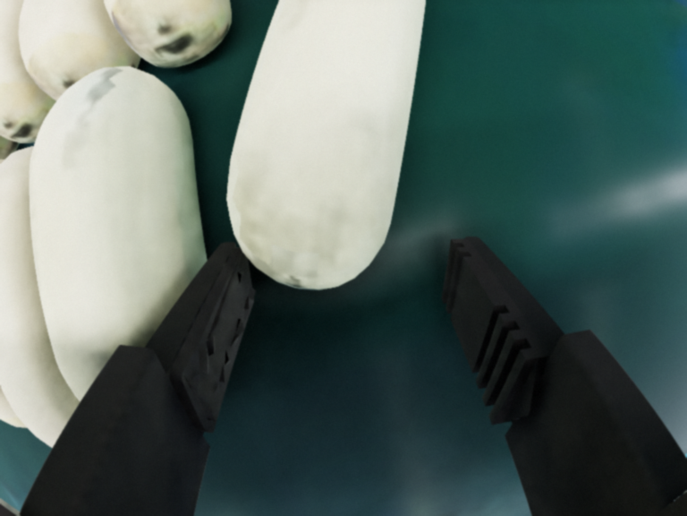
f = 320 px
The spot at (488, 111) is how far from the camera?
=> Approx. 8.3 cm
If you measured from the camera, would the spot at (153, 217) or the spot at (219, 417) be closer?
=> The spot at (153, 217)
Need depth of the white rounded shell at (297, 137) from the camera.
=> Approx. 4.2 cm
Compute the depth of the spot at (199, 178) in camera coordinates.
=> Approx. 8.3 cm
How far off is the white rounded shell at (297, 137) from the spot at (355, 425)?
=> Approx. 8.2 cm
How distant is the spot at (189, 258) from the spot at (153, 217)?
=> Approx. 1.6 cm
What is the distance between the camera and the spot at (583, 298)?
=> Approx. 8.7 cm
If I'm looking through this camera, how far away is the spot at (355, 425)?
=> Approx. 8.9 cm
